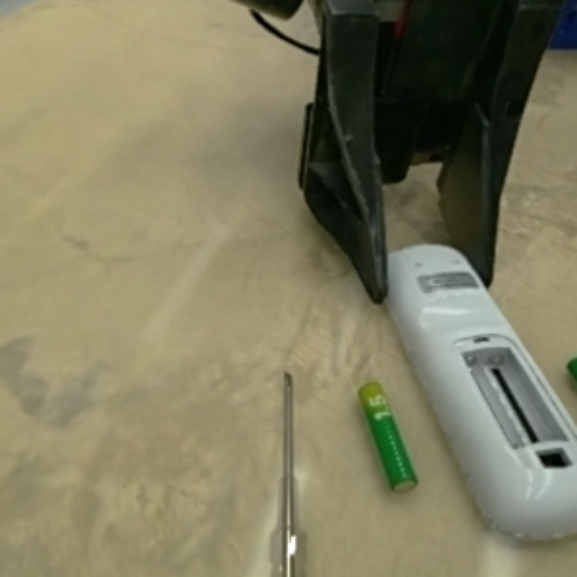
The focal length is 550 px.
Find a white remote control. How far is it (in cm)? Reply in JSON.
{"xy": [516, 467], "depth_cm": 18.1}
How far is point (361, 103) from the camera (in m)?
0.228
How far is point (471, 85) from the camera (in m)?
0.257
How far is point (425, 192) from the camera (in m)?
0.332
